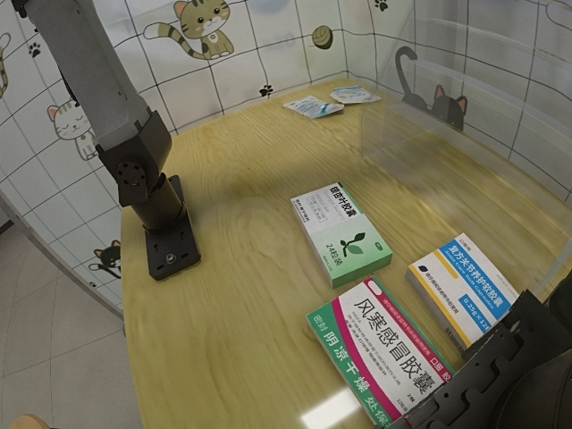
Would the white sachet near x=357, y=95 be farther from the viewpoint than the surface at x=142, y=397? Answer yes or no.
=> Yes.
Would the surface at x=357, y=92 be farther from the viewpoint than the surface at x=448, y=314? Answer yes or no.
=> Yes.
Would the surface at x=375, y=332 be farther from the viewpoint than the surface at x=506, y=357? Answer yes or no.
=> Yes.
Would the surface at x=447, y=332 be farther from the viewpoint than the surface at x=236, y=180? Answer yes or no.
=> No.
How far are the surface at x=357, y=92 and the white sachet near x=357, y=95 from each other in cm? Number only.
=> 1.9
Give me the direct distance from the surface at x=142, y=397 to the surface at x=447, y=332. In cm, please. Number only.
=> 29.7
